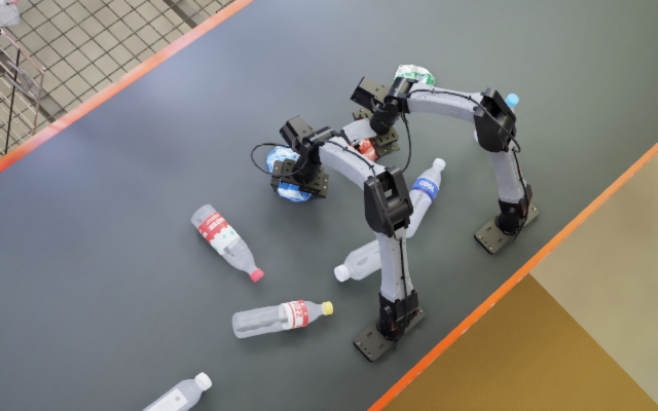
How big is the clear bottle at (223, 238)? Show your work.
Real span ≈ 22.1 cm
Edges: (197, 209), (259, 278)
Span in pixels = √((259 − 197)² + (278 − 209)²) = 93 px
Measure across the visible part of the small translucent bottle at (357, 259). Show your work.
Real span ≈ 7.0 cm
Edges: (353, 251), (366, 276)
Span in pixels = √((366 − 353)² + (276 − 251)²) = 28 px
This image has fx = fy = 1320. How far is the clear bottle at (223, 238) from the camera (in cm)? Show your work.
Distance from the camera = focal length × real span ÷ span in pixels = 1320 × 22.1 ÷ 93 = 313.7 cm
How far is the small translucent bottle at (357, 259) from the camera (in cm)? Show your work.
Distance from the camera = focal length × real span ÷ span in pixels = 1320 × 7.0 ÷ 28 = 330.0 cm
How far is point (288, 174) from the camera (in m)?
3.083
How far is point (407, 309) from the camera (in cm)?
308.0
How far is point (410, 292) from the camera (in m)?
3.069
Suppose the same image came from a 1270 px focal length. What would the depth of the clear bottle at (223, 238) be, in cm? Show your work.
Distance from the camera = focal length × real span ÷ span in pixels = 1270 × 22.1 ÷ 93 = 301.8 cm
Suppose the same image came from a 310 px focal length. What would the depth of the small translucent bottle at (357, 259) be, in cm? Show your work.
Distance from the camera = focal length × real span ÷ span in pixels = 310 × 7.0 ÷ 28 = 77.5 cm
